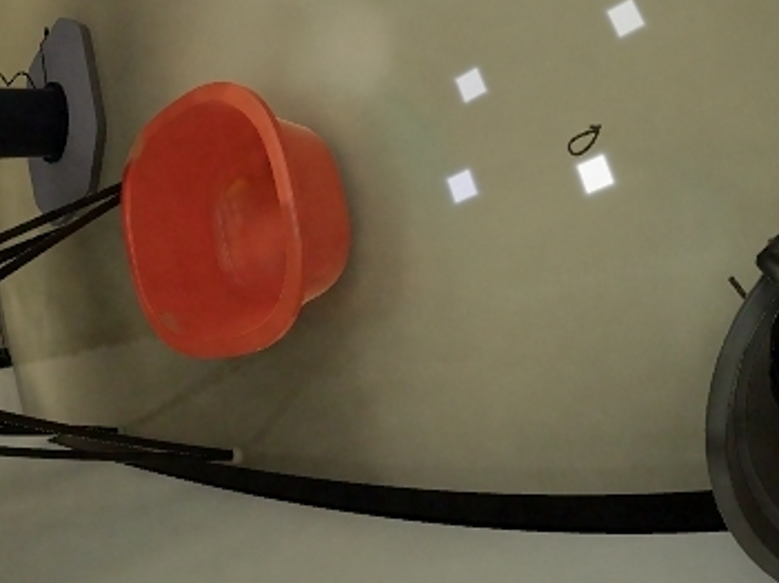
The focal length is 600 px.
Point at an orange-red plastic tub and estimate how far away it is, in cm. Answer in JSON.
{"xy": [271, 182], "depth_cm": 89.4}
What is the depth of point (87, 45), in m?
1.298
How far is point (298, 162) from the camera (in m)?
0.714
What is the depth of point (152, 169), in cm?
91.2
